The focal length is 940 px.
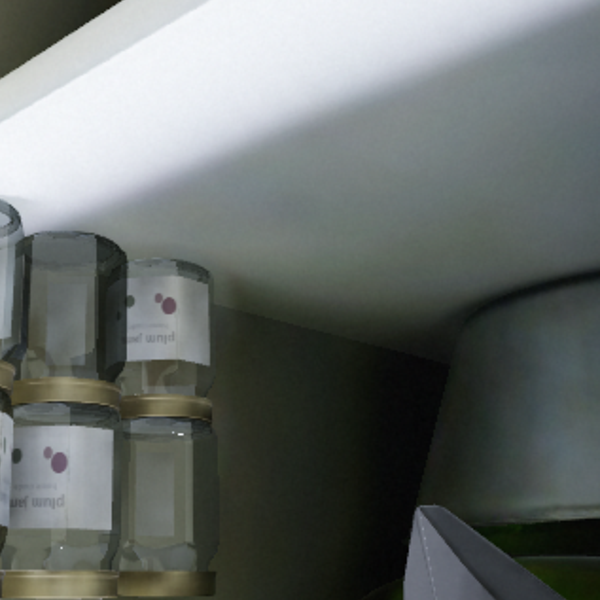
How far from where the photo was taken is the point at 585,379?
1.421ft

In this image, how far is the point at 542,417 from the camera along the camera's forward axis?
436 millimetres

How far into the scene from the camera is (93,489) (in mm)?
349

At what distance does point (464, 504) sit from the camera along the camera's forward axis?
1.470 ft

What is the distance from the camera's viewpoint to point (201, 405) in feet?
1.325

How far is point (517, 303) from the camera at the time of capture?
1.579ft

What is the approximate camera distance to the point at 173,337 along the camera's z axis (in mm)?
400

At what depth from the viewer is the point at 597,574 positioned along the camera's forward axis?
0.427 m

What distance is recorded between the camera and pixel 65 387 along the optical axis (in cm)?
35.3
